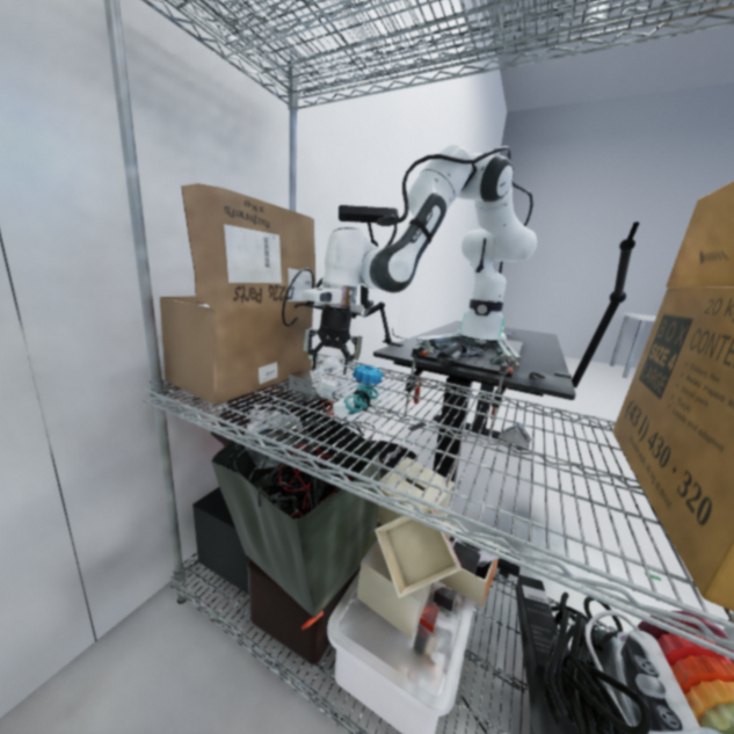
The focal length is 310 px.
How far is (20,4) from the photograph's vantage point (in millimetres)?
513

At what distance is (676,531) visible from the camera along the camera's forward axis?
39.3 centimetres

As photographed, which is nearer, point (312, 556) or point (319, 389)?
point (312, 556)

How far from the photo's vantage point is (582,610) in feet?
3.341

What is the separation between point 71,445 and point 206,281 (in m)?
0.506

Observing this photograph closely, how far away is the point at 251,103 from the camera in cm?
91.5

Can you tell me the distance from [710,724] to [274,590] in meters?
0.825

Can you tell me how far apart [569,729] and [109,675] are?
1.037 metres

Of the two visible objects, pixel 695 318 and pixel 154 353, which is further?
pixel 154 353

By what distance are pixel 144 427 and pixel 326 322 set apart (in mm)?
572

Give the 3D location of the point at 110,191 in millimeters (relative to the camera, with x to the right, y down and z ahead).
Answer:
(-553, -380, 669)

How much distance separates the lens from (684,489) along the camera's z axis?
0.398 m

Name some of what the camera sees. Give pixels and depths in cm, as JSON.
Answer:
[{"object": "open square box", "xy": [433, 552], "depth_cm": 64.6}, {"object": "teal bundled cord", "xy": [346, 406], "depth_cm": 61.3}]

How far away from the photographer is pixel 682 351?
0.487m

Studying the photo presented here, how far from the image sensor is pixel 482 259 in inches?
43.46

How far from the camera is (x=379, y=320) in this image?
2.013 m

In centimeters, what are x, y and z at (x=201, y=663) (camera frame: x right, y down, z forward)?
(-42.7, 76.4, 80.8)

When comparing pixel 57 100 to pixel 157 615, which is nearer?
pixel 57 100
